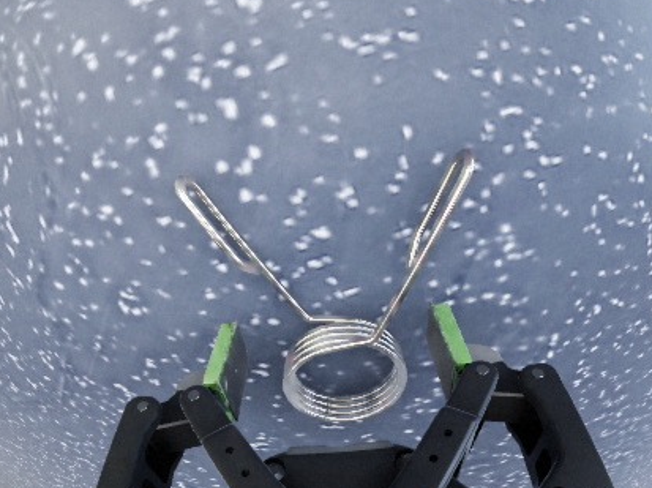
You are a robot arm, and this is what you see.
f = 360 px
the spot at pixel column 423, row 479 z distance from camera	7 centimeters.
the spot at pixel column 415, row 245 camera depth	14 centimeters.
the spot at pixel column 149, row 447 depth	11 centimeters.
